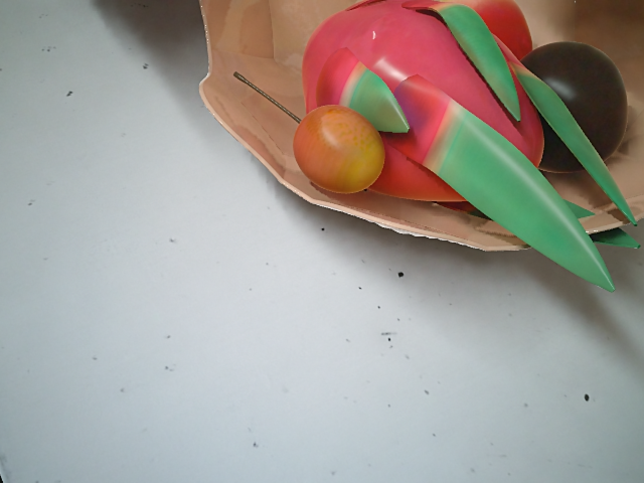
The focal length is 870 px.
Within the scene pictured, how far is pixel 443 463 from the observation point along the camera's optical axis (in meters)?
0.340

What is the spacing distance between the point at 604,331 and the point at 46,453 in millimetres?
240

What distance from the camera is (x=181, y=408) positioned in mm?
347

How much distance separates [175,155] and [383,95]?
127mm

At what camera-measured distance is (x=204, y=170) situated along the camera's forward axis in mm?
430

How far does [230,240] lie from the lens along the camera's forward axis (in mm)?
403

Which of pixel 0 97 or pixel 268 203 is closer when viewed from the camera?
pixel 268 203

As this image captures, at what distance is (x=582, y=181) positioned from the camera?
411 millimetres

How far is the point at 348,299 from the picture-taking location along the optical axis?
1.270ft

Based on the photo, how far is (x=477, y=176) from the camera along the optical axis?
34.2 centimetres

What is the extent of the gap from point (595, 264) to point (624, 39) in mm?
187

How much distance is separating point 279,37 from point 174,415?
20.8cm

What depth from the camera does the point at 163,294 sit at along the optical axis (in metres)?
0.381

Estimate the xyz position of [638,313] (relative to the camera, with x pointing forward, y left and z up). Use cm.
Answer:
(39.5, -14.5, -3.3)

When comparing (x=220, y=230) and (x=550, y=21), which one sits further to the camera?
(x=550, y=21)

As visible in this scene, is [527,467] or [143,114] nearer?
[527,467]

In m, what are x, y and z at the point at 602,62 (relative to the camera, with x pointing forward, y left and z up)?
(0.392, -0.127, 0.081)
